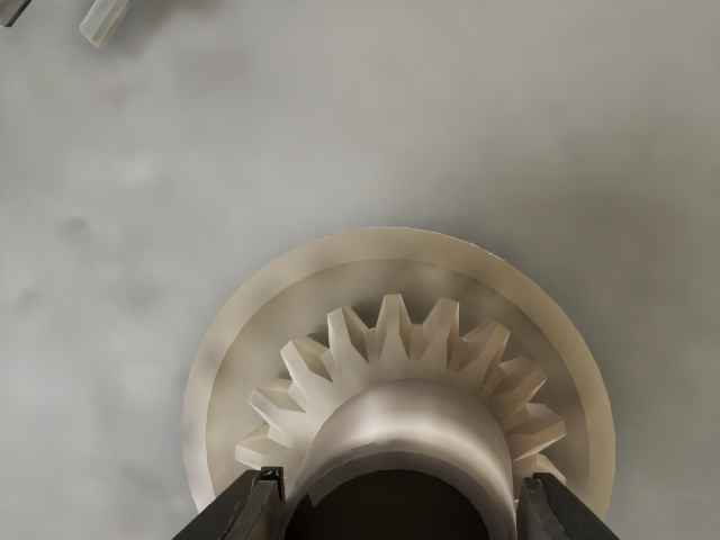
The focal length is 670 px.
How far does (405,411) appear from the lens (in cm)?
8.9

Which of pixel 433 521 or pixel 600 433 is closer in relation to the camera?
pixel 433 521

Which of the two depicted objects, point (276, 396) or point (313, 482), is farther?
point (276, 396)

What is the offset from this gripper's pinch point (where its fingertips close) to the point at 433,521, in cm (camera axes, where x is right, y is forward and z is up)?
(0.4, -1.2, 0.2)

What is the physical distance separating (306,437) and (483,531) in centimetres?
3.1

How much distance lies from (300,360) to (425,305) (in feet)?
0.089

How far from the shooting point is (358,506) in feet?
0.271

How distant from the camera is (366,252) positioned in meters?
0.116

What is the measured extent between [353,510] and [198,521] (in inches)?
0.74

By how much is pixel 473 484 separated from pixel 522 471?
24 millimetres

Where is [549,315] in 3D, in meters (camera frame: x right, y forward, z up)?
(0.033, 0.117, -0.008)

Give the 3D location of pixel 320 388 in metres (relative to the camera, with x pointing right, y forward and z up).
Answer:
(-0.006, 0.101, -0.018)

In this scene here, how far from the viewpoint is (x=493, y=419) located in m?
0.099

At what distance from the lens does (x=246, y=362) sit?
0.122 m

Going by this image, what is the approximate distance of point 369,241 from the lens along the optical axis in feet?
0.383

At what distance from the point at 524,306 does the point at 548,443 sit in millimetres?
24

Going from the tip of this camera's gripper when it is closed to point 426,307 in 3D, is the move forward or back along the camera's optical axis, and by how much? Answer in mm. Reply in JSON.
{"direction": "forward", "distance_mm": 24}

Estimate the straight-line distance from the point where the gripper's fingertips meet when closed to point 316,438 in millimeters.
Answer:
15

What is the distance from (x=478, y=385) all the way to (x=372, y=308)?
1.04 inches

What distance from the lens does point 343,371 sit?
100 millimetres

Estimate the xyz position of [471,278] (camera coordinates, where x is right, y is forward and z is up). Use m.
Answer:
(0.019, 0.116, -0.001)

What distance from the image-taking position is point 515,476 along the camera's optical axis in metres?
0.101

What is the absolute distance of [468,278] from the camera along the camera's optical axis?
0.116 m

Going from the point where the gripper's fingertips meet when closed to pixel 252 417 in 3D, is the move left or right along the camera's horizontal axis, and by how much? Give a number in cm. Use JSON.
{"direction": "left", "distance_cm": 2.5}
